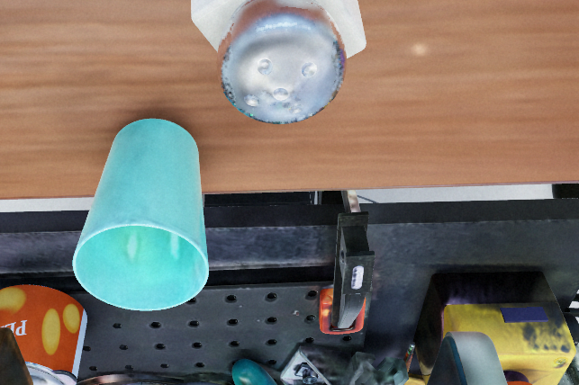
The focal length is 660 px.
How far past the fingertips, in the pointing direction, is the teal cup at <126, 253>, in millimetres?
~107 millimeters
What's the spacing between the jaw tips and the white shaker, in millimetres?
~53 millimeters
What's the distance from the claw tips to point <147, 129>, in millimetres?
~158 millimeters
Is the teal cup sitting left or right of the fingertips?
left
Along the viewing direction, how far away is point <287, 92>, in millimetres?
~123 millimeters
